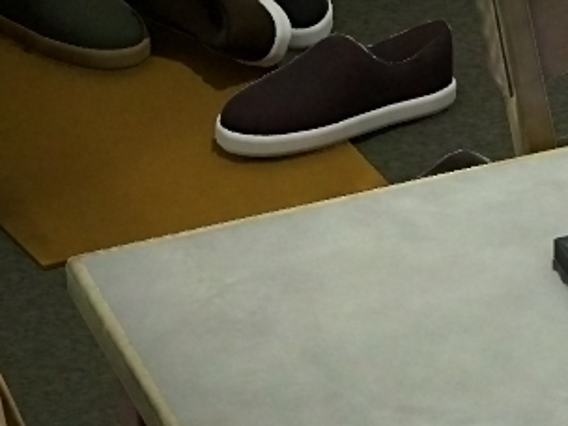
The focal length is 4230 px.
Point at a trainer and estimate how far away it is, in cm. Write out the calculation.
Position in the image: (402, 77)
Edge pixels: (215, 125), (453, 51)
Size in the image = √((453 − 215)² + (125 − 51)²) = 249 px
Physical size ≈ 28.3 cm
Depth = focal length × physical size ÷ size in the image = 4230 × 28.3 ÷ 249 = 480.8 cm
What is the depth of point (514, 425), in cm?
289.5
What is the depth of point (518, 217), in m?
3.114
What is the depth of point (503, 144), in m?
4.649
